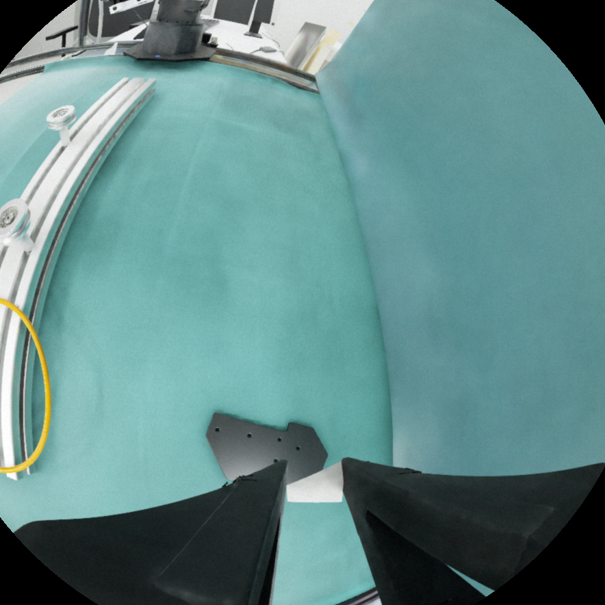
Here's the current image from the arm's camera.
Q1. Say how far pixel (x=208, y=120) is from the white trapezoid at (x=309, y=490). (in centimetres)
A1. approx 40.4 centimetres

Q2. distance camera the silver aluminium rail at (x=21, y=247)
(in centimetres)
A2. 9.8 centimetres from the camera.

Q3. Measure how far pixel (x=549, y=252) and the silver aluminium rail at (x=21, y=247) are from each other. (in centimetres)
A3. That's roughly 40.9 centimetres.

Q4. Give me the range from the camera to pixel (x=209, y=186). (in centimetres)
A4. 23.0 centimetres or so.

Q5. Need depth of pixel (x=370, y=381) from the camera. (in centimetres)
A5. 23.1 centimetres from the camera.

Q6. Depth of pixel (x=237, y=382) from the viewer? (in centimetres)
A6. 17.7 centimetres from the camera.

Q7. Is it the case that the white trapezoid at (x=309, y=490) lies farther from the camera than pixel (x=454, y=134)?
A7. No

Q8. Can you tell if pixel (x=207, y=168) is closer to the camera than pixel (x=549, y=252)?
A8. No

